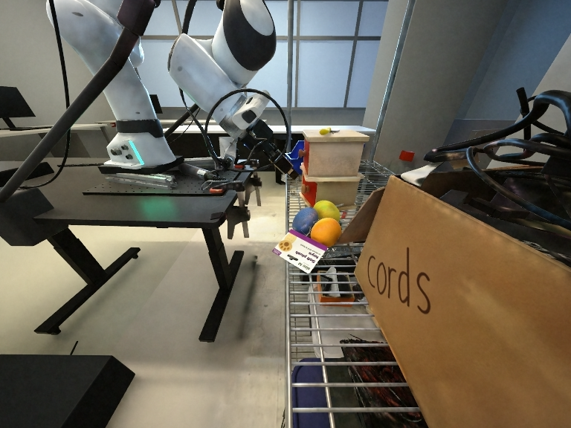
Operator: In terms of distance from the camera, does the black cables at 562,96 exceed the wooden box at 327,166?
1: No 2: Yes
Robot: 1
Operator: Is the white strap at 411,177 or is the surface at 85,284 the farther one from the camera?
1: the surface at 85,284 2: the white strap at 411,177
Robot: 1
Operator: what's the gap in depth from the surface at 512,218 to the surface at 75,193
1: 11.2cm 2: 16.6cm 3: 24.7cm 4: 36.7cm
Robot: 4
